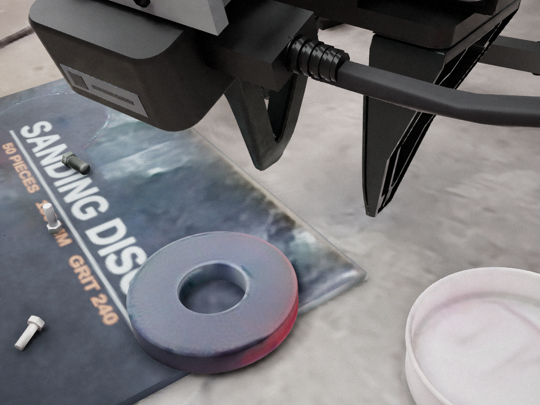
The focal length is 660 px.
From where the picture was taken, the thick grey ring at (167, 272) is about 38.5 cm away.
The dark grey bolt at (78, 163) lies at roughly 48.9 cm from the camera.
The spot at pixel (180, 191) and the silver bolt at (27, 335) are 15.1 cm apart.
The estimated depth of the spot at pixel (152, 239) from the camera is 43.0 cm.
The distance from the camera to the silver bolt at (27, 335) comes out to 36.4 cm.
